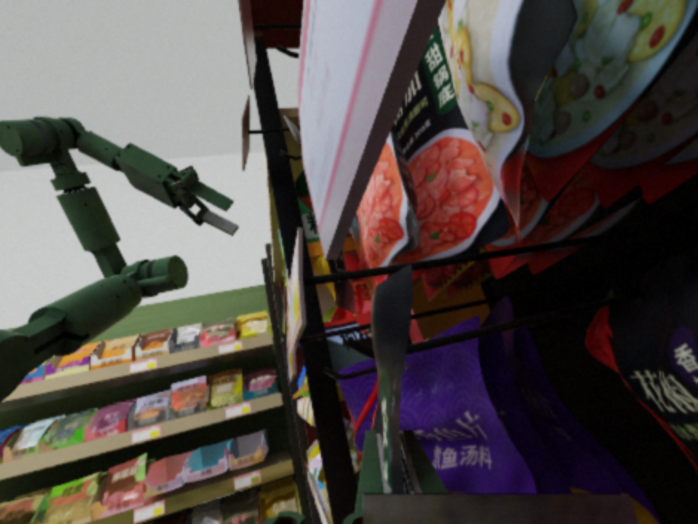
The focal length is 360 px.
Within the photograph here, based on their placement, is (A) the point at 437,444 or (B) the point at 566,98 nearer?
(B) the point at 566,98

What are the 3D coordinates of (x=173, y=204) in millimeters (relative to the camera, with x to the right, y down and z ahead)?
(-333, -111, 689)

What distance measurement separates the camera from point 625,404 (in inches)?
14.20

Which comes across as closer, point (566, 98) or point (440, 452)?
point (566, 98)

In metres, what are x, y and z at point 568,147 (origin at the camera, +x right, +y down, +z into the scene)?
(0.120, -0.063, 0.191)

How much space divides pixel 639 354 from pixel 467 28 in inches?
9.89

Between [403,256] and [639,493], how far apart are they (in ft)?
0.83

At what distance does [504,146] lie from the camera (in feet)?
0.50

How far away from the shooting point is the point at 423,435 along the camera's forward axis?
1.111 ft

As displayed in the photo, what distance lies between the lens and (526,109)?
0.384ft

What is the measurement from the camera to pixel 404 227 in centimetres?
21.6

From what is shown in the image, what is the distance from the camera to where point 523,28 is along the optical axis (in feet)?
0.33

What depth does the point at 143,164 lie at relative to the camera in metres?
0.63

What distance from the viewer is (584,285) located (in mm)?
371

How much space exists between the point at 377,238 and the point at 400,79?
8.68 inches

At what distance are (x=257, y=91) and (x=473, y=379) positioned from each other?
53.0 cm

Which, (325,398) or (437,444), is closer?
(437,444)
